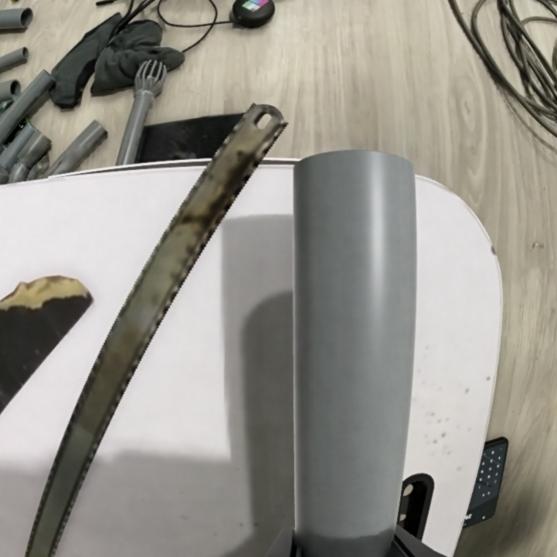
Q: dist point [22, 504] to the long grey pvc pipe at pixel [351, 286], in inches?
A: Just about 8.7 in.
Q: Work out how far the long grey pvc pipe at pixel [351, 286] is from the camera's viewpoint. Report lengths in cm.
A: Its depth is about 7.9 cm.
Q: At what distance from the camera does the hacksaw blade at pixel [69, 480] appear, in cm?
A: About 14.5 cm from the camera.
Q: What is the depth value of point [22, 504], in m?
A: Depth: 0.144 m.
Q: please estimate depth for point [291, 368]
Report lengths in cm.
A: Looks like 15.3 cm.
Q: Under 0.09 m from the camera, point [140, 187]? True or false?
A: false
